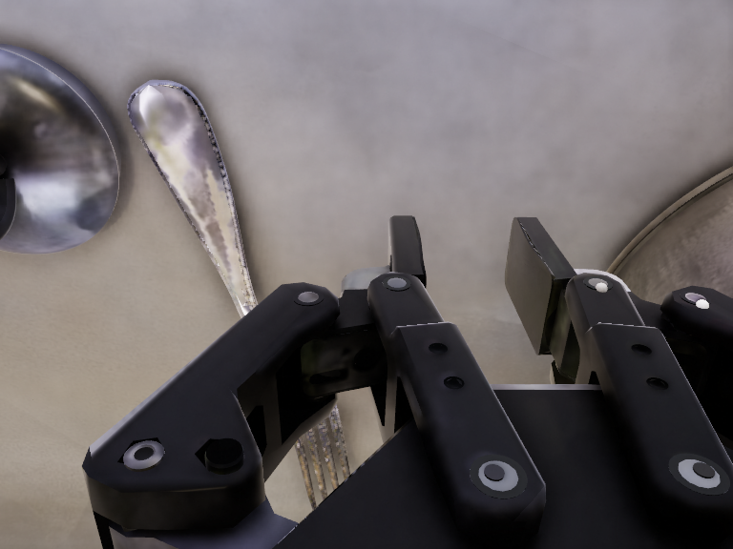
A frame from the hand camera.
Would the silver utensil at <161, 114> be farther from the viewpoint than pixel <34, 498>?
No.
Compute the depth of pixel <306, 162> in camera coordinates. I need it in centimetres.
The camera is 21.8 centimetres from pixel <306, 162>.
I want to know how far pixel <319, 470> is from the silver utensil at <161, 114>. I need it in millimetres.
Straight line: 178 millimetres.
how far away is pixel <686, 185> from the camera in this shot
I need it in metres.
The depth is 0.224 metres.
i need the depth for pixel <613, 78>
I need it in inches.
Somewhere near 7.9 inches.
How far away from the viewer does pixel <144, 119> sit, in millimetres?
It's about 205 millimetres away.
